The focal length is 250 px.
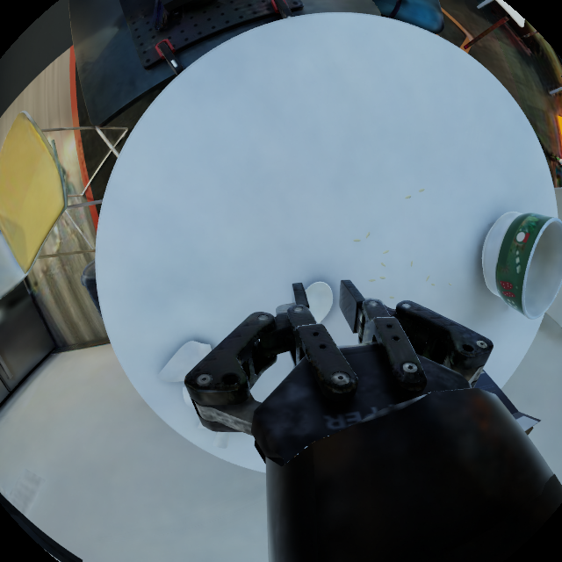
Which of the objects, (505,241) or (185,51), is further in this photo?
(185,51)

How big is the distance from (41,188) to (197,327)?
0.702m

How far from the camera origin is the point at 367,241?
233mm

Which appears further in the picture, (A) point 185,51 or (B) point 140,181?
(A) point 185,51

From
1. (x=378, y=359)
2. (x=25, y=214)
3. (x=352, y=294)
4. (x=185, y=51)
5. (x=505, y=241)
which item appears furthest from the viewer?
(x=25, y=214)

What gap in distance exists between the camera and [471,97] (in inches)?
6.81

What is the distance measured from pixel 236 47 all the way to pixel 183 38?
9.59 inches

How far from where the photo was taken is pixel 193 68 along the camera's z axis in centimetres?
16.6

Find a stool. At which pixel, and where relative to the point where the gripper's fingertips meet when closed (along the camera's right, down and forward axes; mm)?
(28, 173), offset (-805, -339, 244)

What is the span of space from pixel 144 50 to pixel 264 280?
467mm

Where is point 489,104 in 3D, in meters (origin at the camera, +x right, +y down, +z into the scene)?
(0.264, -0.223, 0.173)

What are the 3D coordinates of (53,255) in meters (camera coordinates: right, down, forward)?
(-0.873, -0.096, 0.657)

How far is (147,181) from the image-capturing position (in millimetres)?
204

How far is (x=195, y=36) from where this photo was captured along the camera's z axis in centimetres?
25.3

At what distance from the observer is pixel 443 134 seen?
0.635 ft

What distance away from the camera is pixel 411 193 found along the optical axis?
217 mm

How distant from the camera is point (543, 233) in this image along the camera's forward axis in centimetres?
18.1

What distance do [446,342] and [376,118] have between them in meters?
0.209
